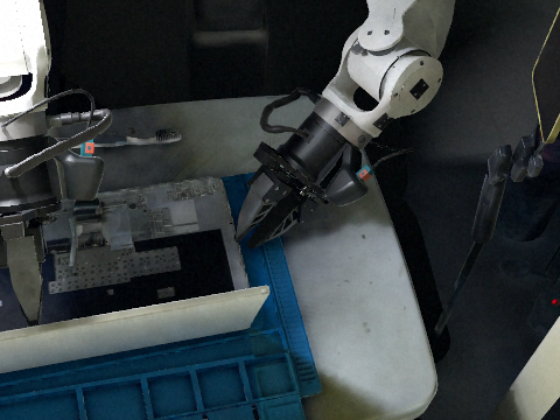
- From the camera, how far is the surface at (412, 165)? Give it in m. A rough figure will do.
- 2.1 metres
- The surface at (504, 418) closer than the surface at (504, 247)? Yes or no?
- yes
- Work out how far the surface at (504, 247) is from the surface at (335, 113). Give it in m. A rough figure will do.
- 1.0 metres
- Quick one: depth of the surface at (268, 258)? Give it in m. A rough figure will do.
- 1.1 metres
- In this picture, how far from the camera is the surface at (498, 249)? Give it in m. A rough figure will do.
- 2.0 metres
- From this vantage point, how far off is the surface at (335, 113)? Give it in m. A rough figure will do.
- 1.1 metres
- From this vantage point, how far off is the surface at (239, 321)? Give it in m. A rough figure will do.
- 1.0 metres
